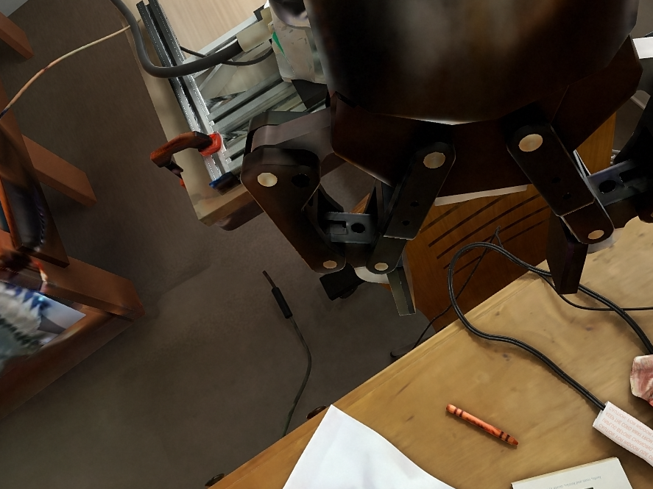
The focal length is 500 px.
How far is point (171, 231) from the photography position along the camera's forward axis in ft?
5.491

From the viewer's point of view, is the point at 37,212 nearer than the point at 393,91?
No

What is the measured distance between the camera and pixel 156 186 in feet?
5.770

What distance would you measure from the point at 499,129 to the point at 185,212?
163.2cm

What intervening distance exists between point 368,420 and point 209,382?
97.9 cm

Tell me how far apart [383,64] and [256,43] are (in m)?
0.684

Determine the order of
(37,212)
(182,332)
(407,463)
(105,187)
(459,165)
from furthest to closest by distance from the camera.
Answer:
(105,187) > (182,332) > (37,212) > (407,463) > (459,165)

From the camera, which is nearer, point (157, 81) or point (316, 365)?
point (157, 81)

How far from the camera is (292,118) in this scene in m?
0.160

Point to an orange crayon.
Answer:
(491, 430)

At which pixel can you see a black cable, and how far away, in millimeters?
(622, 435), 483 millimeters

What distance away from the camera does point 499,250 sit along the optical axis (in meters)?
0.599

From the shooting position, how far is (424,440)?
0.552m

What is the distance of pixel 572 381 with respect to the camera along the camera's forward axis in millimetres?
524

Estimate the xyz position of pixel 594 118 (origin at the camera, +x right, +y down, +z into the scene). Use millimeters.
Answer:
(72, -34, 135)

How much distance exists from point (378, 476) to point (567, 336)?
260mm

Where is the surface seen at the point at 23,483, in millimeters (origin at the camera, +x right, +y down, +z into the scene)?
(-939, 742, 1532)

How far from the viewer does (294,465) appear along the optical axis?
0.586m

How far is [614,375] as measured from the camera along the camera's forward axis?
0.517 m
